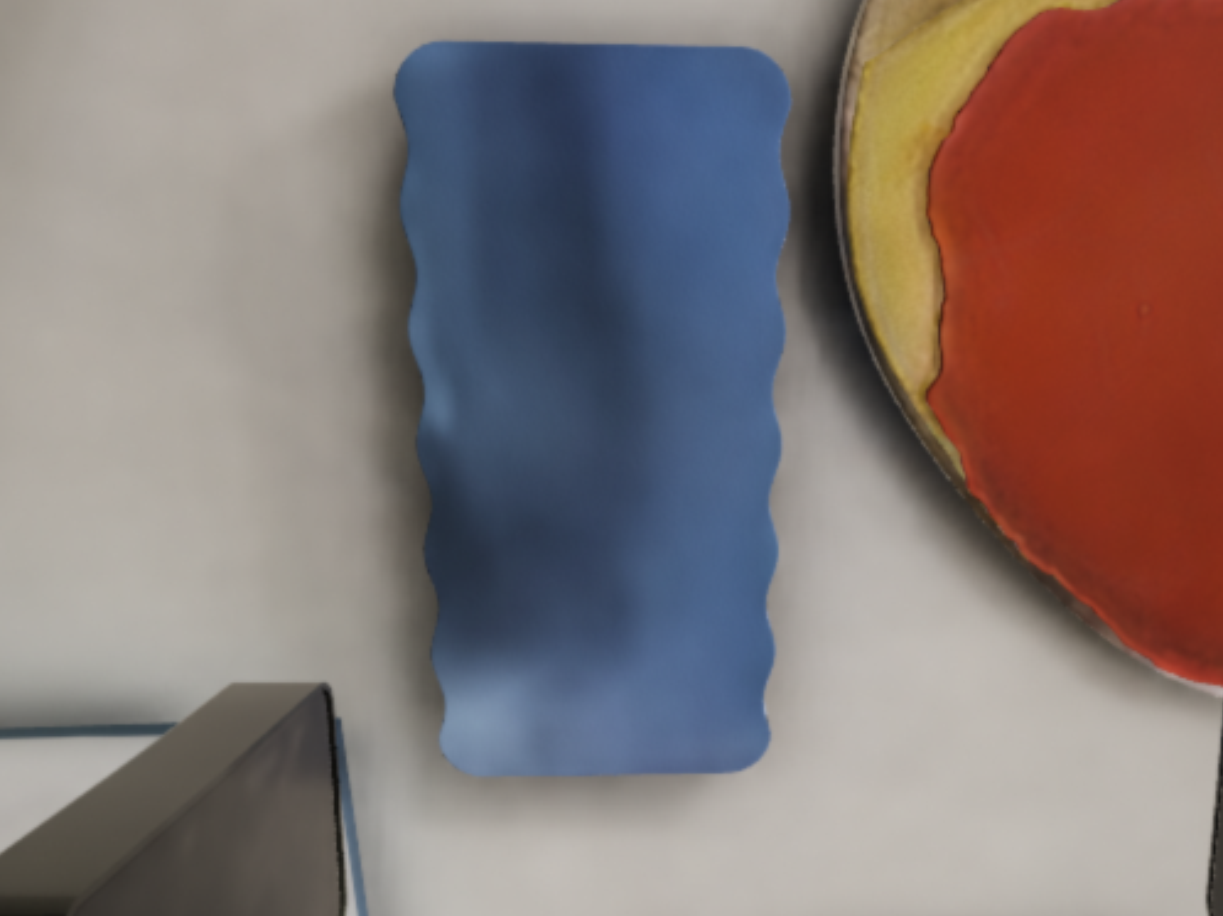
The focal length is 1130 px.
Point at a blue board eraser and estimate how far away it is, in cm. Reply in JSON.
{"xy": [629, 175], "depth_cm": 14.9}
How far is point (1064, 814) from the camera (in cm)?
20.8
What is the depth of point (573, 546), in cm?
16.4
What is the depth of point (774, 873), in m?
0.21
